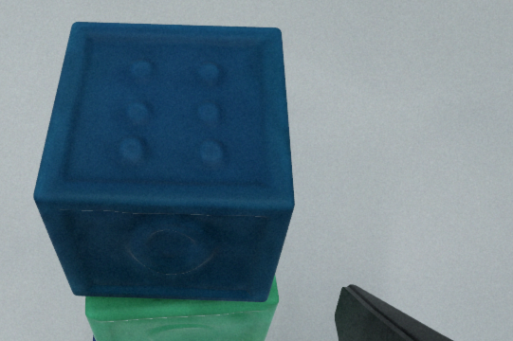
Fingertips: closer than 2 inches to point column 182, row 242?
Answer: yes
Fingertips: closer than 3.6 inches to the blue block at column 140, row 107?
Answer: yes
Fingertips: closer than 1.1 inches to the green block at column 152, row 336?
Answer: no
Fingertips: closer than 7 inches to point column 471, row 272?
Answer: no
